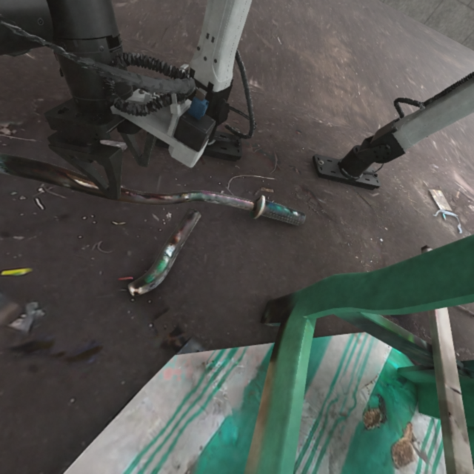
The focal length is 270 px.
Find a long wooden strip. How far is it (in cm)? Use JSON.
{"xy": [450, 428], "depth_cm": 29.8}
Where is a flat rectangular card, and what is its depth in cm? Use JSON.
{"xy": [436, 195], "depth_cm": 83.8}
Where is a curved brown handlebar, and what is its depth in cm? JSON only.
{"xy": [32, 165], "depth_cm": 37.5}
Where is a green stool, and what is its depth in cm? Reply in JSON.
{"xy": [276, 425], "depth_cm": 27.0}
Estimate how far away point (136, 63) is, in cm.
22.2
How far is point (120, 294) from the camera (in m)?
0.39
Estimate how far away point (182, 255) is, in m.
0.46
